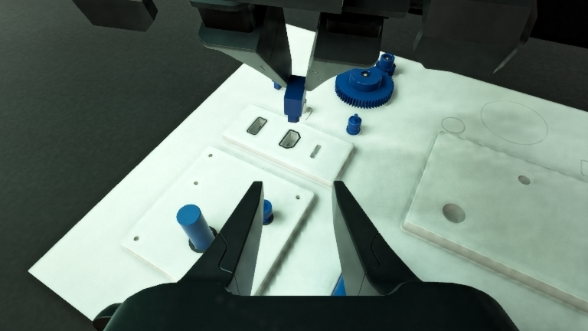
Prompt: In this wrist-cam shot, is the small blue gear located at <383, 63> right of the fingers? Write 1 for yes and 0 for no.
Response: 1

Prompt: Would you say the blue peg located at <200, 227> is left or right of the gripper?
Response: That's left.

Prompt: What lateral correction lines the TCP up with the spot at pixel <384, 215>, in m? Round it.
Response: Something like 0.07 meters right.

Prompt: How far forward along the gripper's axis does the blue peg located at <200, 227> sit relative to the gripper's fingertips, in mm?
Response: About 26 millimeters, forward only.

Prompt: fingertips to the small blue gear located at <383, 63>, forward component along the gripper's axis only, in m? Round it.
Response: 0.23 meters.

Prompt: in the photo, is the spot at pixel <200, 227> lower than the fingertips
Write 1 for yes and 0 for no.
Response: 1.

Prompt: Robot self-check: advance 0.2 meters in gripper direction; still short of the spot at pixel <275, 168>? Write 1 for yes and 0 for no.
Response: 0

